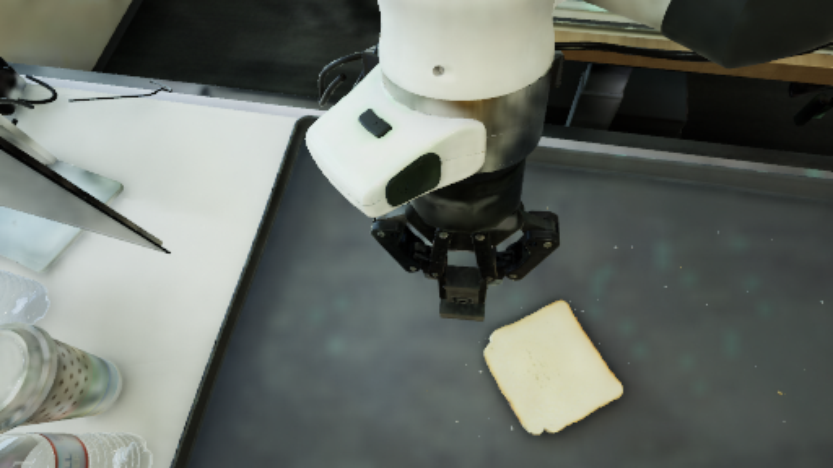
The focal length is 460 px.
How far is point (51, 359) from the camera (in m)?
0.392
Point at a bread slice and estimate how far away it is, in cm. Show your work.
Location: (521, 351)
Endpoints: (504, 394), (591, 343)
Apparent size = sqrt((591 - 504)**2 + (394 - 343)**2) = 101 px
True size ~ 9.9 cm
Depth = focal length * true size / apparent size = 460 * 9.9 / 101 = 45.1 cm
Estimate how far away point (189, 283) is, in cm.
53.3
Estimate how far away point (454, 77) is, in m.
0.201
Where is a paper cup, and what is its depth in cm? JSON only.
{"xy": [88, 376], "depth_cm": 44.2}
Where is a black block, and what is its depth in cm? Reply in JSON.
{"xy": [462, 304], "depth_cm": 42.6}
